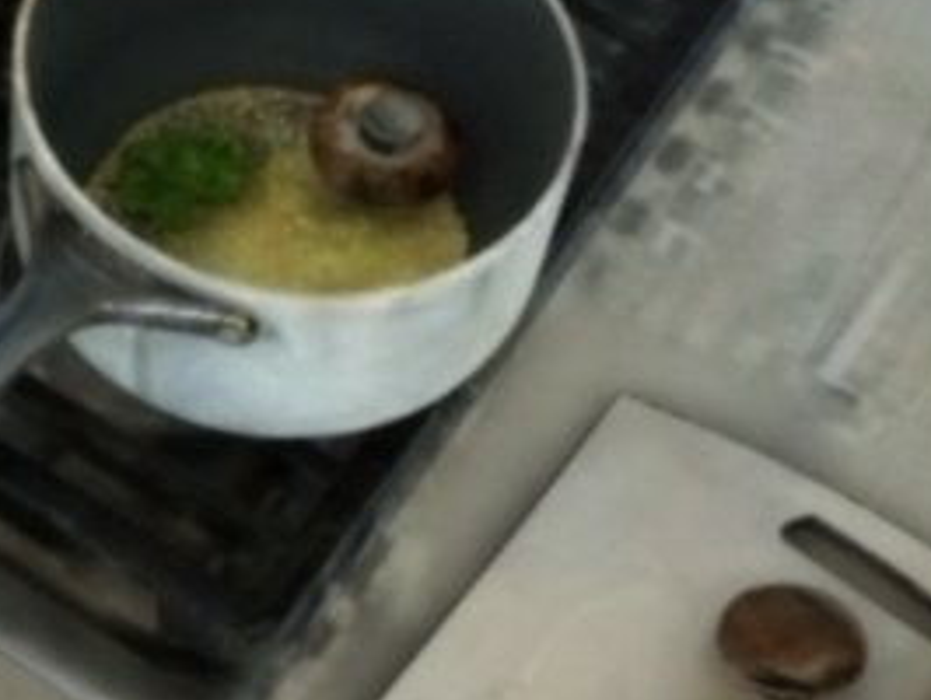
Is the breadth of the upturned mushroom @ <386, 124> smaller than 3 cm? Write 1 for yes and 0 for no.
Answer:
0
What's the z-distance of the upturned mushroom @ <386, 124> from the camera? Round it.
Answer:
It's 100 cm away.
